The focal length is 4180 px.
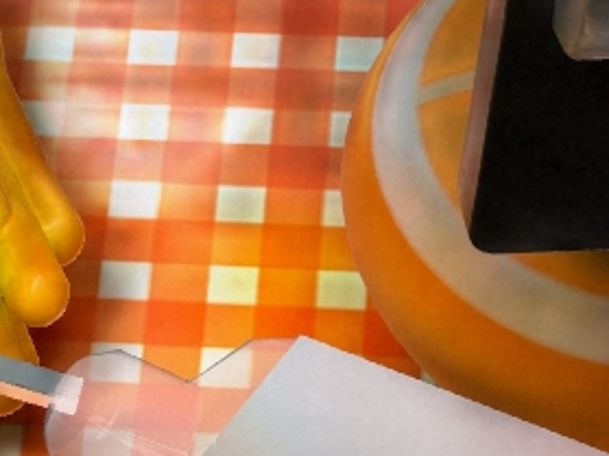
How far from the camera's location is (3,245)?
15.30 inches

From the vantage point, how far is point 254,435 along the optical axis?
37.0 centimetres

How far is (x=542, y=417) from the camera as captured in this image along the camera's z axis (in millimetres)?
371

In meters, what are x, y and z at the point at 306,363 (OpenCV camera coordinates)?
(0.000, 0.012, 0.376)

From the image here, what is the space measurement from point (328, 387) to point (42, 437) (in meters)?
0.033

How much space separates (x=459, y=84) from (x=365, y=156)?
12 millimetres

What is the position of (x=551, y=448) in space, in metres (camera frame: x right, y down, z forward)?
(0.022, 0.019, 0.368)

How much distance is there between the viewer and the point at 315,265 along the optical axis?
40.8 centimetres

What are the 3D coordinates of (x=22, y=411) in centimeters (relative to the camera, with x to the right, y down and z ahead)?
(-2.7, 1.7, 39.5)

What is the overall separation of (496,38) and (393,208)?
0.050 m

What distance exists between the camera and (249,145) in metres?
0.418

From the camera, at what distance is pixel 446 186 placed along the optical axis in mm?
368

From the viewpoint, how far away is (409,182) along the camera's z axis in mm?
371

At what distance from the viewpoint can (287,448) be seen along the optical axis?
1.212 ft

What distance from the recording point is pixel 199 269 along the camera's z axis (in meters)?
0.407
